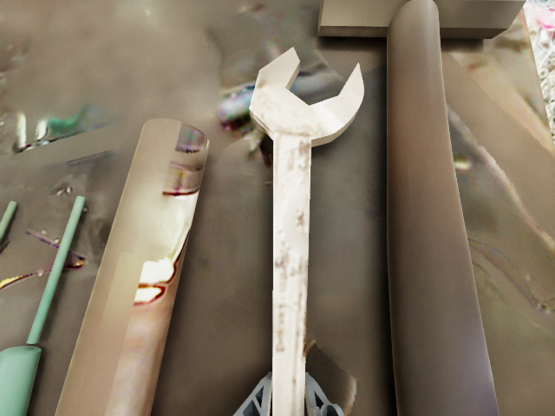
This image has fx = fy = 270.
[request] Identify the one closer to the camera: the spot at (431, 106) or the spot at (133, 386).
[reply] The spot at (133, 386).
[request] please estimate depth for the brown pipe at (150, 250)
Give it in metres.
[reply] 0.109 m.
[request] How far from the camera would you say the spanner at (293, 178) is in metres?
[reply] 0.125 m.
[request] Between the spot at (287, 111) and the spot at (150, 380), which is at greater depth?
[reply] The spot at (287, 111).
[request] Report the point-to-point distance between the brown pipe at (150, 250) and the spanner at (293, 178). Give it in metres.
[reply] 0.068 m.
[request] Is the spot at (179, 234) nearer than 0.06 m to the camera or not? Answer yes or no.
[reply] No.
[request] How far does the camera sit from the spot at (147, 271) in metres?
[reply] 0.107 m.
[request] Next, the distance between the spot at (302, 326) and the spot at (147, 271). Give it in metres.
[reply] 0.065 m.
